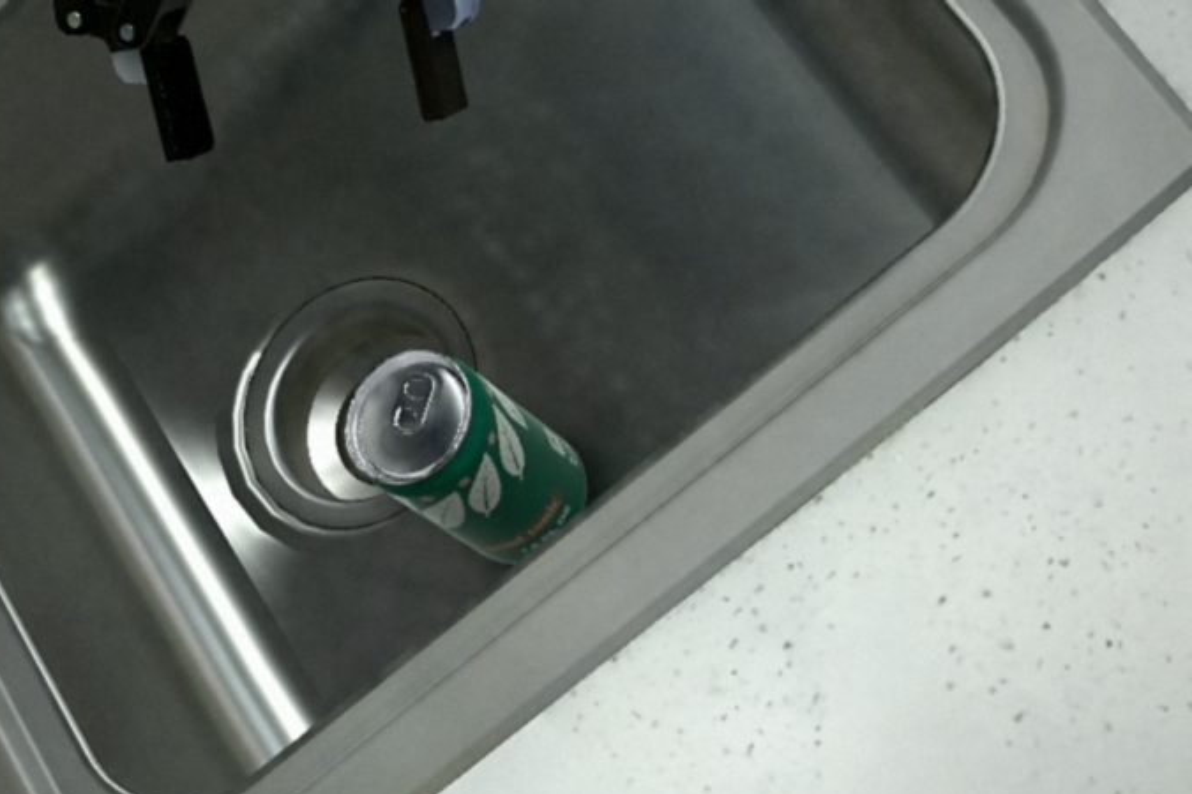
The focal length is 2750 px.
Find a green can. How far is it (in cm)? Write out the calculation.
Location: (495, 466)
Edge pixels: (420, 514), (508, 397)
Size in the image = √((508 - 420)² + (514 - 397)²) = 146 px
Real size ≈ 5.6 cm
Distance from the camera = focal length × real size / size in the image = 2750 × 5.6 / 146 = 105.5 cm
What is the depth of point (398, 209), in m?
1.20
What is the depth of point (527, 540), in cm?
109.3
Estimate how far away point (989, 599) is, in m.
0.90
